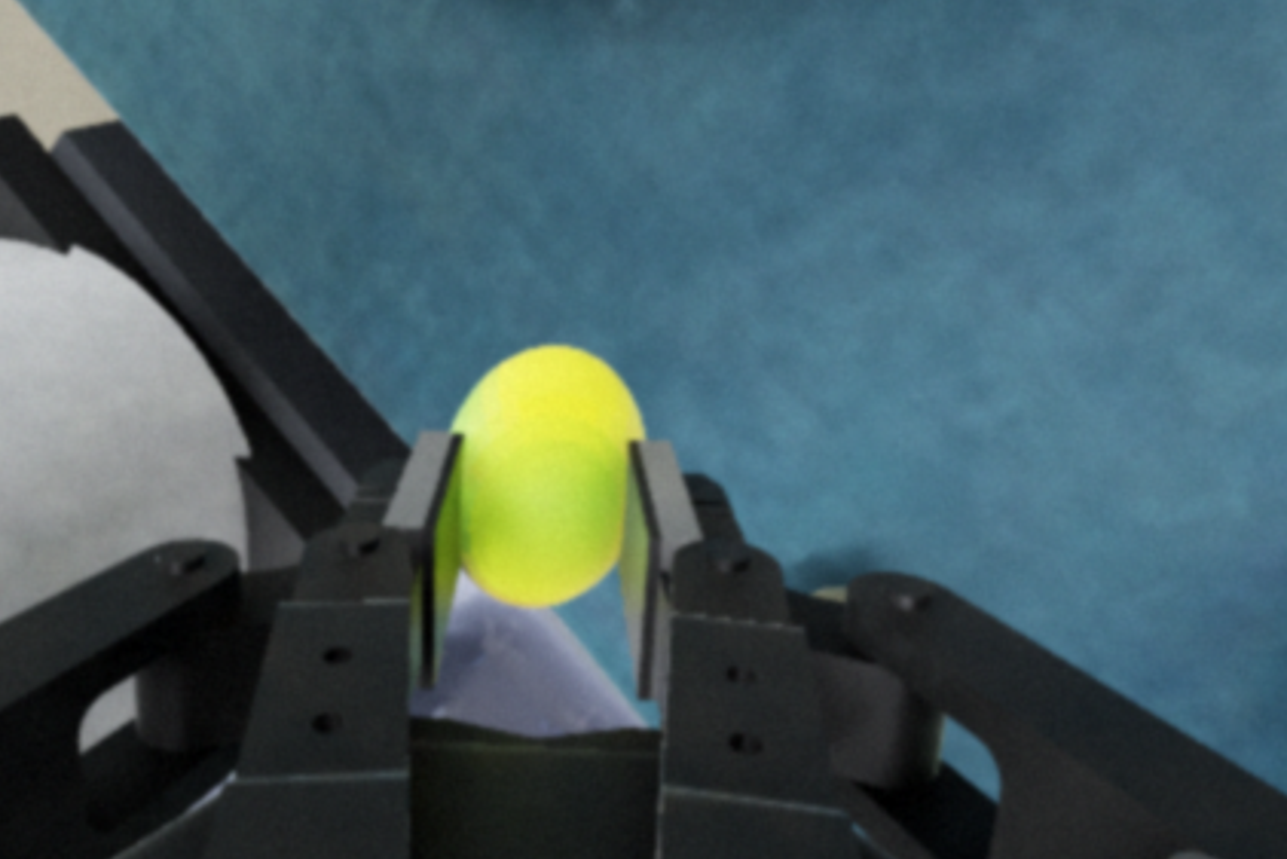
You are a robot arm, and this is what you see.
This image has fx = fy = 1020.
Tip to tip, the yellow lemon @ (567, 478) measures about 3.9 cm.
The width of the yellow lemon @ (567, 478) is 2.5 cm.
